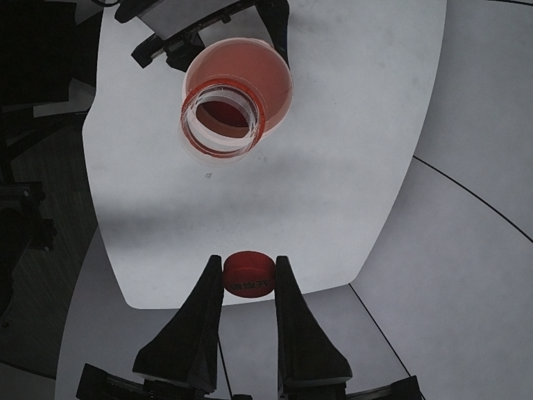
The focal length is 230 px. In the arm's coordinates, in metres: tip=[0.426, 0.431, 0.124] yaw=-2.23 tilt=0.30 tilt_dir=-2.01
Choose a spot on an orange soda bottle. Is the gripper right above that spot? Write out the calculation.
Orange soda bottle: at (218, 129)
Where the gripper would land: (213, 145)
Error right in the image ≈ -0.003 m
Error up in the image ≈ 0.062 m
Image right, in the arm's axes = (cos(yaw), sin(yaw)) = (cos(-2.23), sin(-2.23)) = (-0.612, -0.790)
Image up, in the arm's axes = (-sin(yaw), cos(yaw)) = (0.790, -0.612)
Move = error right · image right + error up · image up = -0.003 · (-0.612, -0.790) + 0.062 · (0.790, -0.612) = (0.051, -0.036) m
Goal = tip + move = (0.426, 0.431) + (0.051, -0.036) = (0.477, 0.395) m
Length of the move = √(0.051² + (-0.036)²) = 0.062 m
Lined up (within 0.02 m)? 0.062 ≥ 0.02, so no
